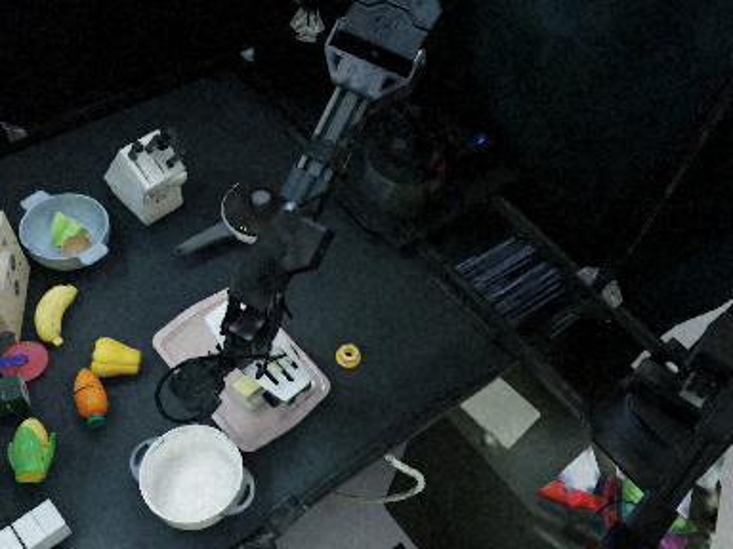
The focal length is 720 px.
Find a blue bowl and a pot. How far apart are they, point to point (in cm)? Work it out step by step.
Blue bowl: at (41, 239), depth ≈ 104.7 cm
Pot: at (203, 458), depth ≈ 89.6 cm
Offset across the image ≈ 38.9 cm
Depth offset = 104.7 - 89.6 = 15.1 cm
Straight-line distance = √(offset across the image² + depth offset²) = √(38.9² + 15.1²) = 41.7 cm
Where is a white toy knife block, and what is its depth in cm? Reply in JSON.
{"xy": [138, 187], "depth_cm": 102.0}
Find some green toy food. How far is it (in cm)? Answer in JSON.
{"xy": [58, 235], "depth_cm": 103.1}
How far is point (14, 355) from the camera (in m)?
0.942
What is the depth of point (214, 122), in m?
1.239
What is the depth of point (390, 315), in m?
1.050
